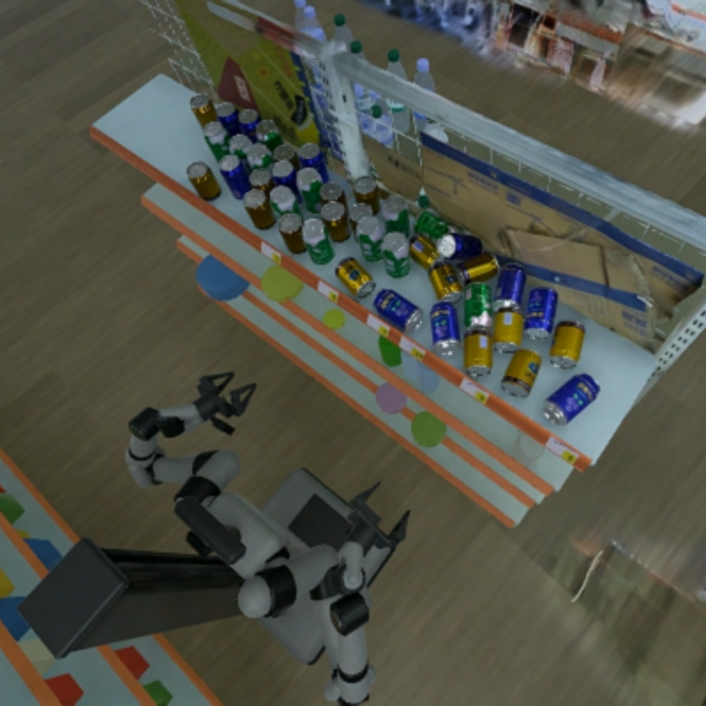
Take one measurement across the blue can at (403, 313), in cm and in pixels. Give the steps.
Actual size ≈ 12.4 cm
Opposite edges: (376, 295), (419, 324)
Size in the image = √((419 - 376)² + (324 - 295)²) = 52 px
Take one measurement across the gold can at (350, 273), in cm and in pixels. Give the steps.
Actual size ≈ 10.8 cm
Opposite edges: (339, 262), (370, 293)
Size in the image = √((370 - 339)² + (293 - 262)²) = 44 px
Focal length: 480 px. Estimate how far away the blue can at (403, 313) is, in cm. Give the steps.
Distance = focal length · actual size / size in the image = 480 · 12.4 / 52 = 114.5 cm
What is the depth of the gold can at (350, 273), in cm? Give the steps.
Distance = focal length · actual size / size in the image = 480 · 10.8 / 44 = 117.8 cm
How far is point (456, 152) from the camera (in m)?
0.96
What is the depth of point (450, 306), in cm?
110.1
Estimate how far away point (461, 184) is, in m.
1.04
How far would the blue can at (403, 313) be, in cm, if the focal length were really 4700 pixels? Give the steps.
Distance = focal length · actual size / size in the image = 4700 · 12.4 / 52 = 1120.8 cm
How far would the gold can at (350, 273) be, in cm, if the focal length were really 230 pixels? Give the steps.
Distance = focal length · actual size / size in the image = 230 · 10.8 / 44 = 56.5 cm
